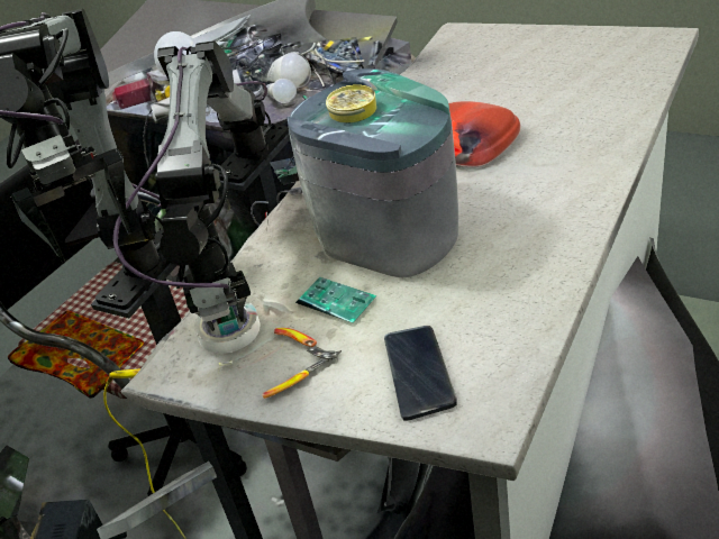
From the look of it, the clear tape roll located at x=244, y=332 is 5 feet from the camera.
Between the clear tape roll located at x=244, y=332 and the black smartphone located at x=435, y=387, the distance is 1 foot.
For point x=443, y=421 versus the round shallow tin located at x=357, y=98, the deeper object is the round shallow tin located at x=357, y=98.
The distance between the lens and the large grey container located at x=409, y=193 is 5 feet.
